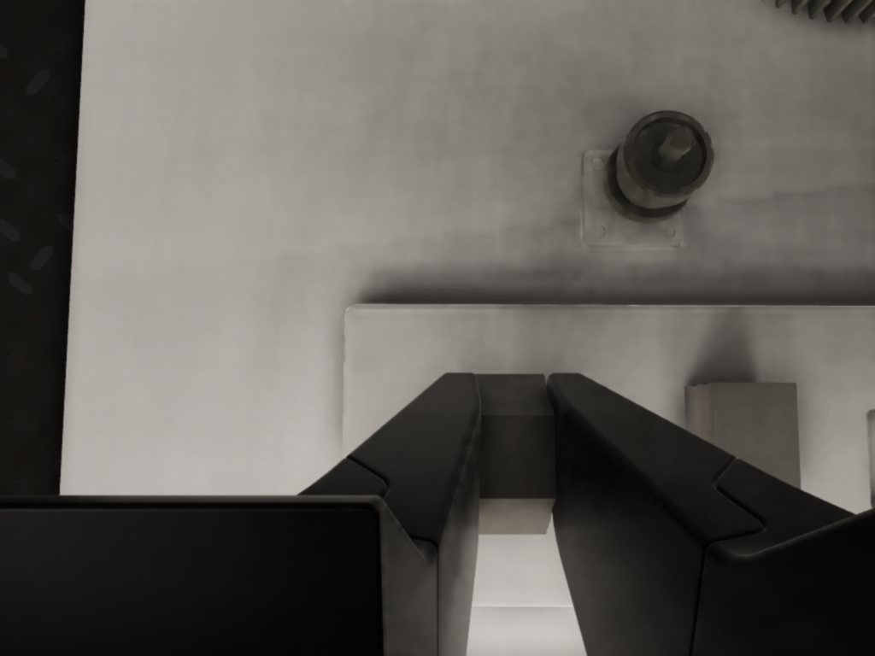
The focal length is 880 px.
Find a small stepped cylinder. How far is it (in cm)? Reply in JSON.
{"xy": [649, 164], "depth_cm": 13.3}
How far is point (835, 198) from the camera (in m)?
0.16
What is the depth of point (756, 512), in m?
0.07
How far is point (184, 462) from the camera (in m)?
0.15
